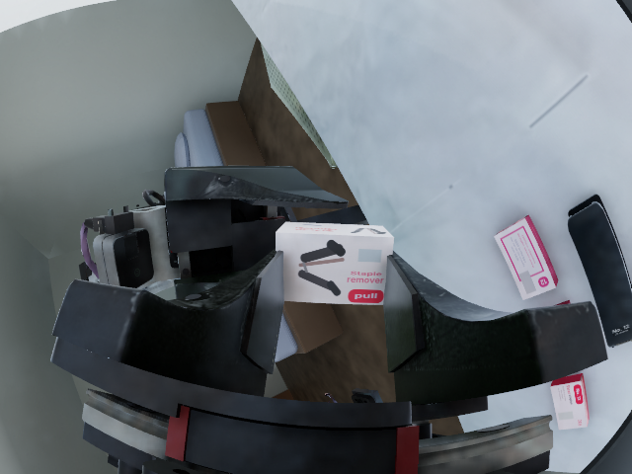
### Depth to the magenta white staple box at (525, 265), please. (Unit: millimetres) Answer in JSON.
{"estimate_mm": 185}

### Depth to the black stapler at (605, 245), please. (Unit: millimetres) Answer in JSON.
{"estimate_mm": 103}

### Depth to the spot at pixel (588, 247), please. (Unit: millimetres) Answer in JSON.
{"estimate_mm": 115}

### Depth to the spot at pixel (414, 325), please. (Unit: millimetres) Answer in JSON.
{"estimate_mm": 82}

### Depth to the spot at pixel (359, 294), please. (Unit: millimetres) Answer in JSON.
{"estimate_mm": 136}

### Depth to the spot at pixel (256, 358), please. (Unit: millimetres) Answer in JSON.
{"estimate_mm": 90}

